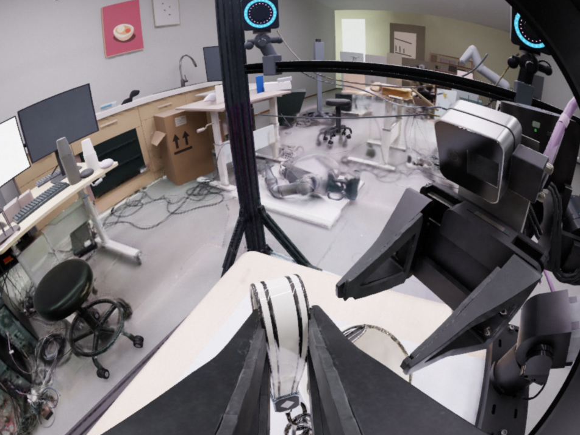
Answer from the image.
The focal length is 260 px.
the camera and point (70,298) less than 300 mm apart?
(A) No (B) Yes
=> (A)
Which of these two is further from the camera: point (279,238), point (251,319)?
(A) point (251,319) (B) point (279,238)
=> (B)
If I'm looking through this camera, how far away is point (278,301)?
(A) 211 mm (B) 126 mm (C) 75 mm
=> (C)
